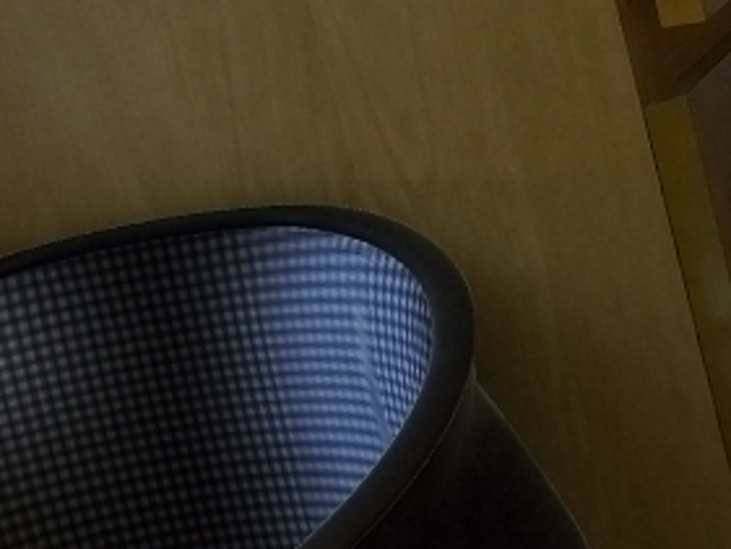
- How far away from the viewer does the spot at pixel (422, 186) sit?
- ~856 mm.
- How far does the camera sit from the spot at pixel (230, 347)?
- ~891 mm.
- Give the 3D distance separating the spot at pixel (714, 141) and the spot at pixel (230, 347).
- ~240 mm.
